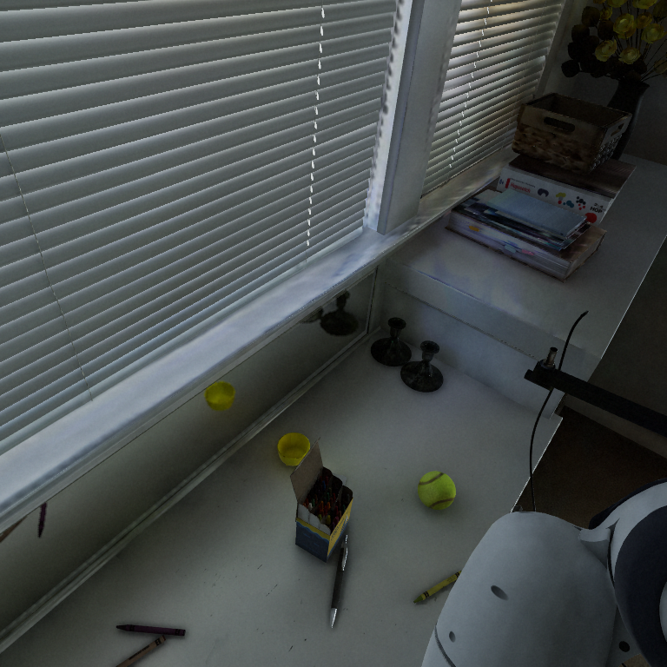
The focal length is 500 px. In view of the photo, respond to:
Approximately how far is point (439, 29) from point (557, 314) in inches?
21.25

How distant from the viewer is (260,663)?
2.170 ft

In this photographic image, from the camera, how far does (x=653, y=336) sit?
1.878 meters

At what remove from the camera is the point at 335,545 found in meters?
0.786

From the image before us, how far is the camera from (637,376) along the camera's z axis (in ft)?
6.538

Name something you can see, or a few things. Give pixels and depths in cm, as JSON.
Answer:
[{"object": "tennis ball", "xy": [441, 489], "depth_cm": 81.5}, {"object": "thick book", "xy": [516, 243], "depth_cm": 106.9}, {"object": "basket", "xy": [547, 126], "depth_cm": 115.6}, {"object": "crayon box", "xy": [313, 540], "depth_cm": 74.7}, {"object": "pale blue book", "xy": [535, 208], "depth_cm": 110.8}, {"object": "candlestick", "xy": [425, 382], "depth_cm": 106.1}]

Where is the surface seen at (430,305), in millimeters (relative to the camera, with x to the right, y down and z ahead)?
(205, -60, 1057)

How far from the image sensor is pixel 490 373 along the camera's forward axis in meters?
1.063

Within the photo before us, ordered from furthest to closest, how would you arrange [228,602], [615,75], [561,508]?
[561,508], [615,75], [228,602]

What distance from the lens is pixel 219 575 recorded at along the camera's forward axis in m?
0.742

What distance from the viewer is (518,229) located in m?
1.066

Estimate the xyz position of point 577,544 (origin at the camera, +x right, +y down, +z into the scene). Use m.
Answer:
(0.162, 0.140, 0.330)

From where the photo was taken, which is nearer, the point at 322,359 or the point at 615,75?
the point at 322,359

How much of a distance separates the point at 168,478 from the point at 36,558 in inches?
7.98

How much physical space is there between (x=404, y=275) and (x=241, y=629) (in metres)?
0.701

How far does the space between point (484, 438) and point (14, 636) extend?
0.808 meters

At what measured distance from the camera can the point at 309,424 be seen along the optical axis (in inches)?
38.13

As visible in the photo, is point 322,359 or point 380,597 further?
point 322,359
